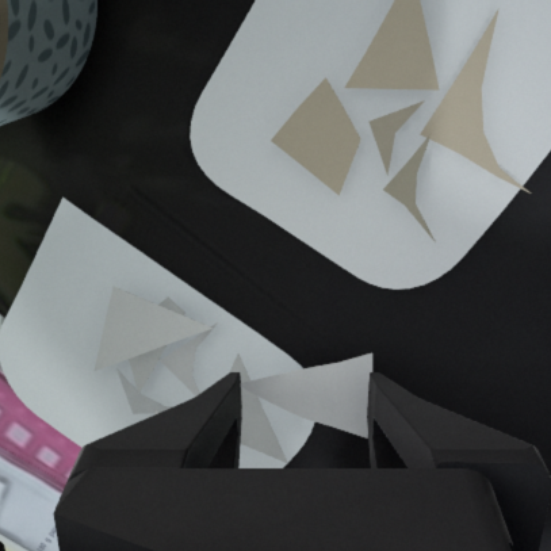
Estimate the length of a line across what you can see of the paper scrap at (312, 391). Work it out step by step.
Actual size ~ 3.5 cm
Endpoints: (242, 388), (368, 395)
Apparent size = sqrt((368 - 242)**2 + (395 - 388)**2) = 126 px
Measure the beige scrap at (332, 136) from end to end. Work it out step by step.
Actual size ~ 2.0 cm
Endpoints: (297, 108), (354, 154)
Apparent size = sqrt((354 - 297)**2 + (154 - 108)**2) = 73 px
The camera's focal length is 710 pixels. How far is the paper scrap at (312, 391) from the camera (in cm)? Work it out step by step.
Depth = focal length * actual size / apparent size = 710 * 3.5 / 126 = 19.7 cm
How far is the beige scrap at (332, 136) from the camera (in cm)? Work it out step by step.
Depth = focal length * actual size / apparent size = 710 * 2.0 / 73 = 19.5 cm
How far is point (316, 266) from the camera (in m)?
0.214
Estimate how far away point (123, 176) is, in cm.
21.4
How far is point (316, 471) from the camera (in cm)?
11.6
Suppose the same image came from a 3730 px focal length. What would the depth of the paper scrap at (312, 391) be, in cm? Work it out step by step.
Depth = focal length * actual size / apparent size = 3730 * 3.5 / 126 = 103.6 cm
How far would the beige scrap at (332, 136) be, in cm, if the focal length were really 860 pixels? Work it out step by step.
Depth = focal length * actual size / apparent size = 860 * 2.0 / 73 = 23.6 cm
